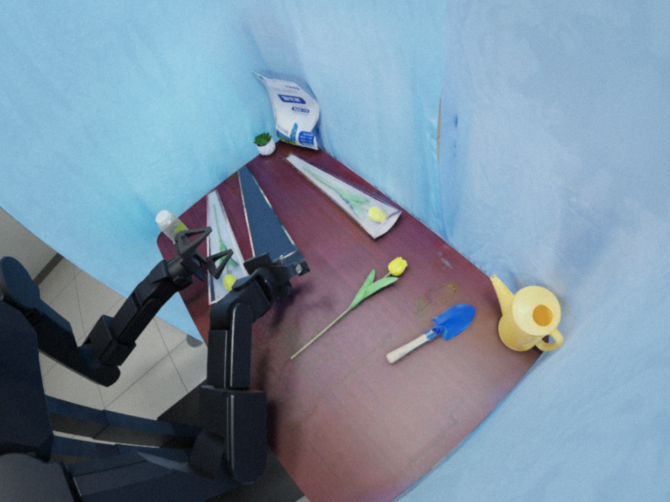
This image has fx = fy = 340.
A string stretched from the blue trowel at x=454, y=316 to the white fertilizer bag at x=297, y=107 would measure 742mm.
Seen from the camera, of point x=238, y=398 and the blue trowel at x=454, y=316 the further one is the blue trowel at x=454, y=316.
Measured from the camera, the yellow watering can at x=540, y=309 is 586mm away.
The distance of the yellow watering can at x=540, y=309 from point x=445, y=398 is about 262mm.
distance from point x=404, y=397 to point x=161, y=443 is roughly 712mm
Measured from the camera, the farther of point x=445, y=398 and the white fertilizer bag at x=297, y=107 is the white fertilizer bag at x=297, y=107.
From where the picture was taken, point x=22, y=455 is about 227mm away.
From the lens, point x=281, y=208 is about 933mm away.
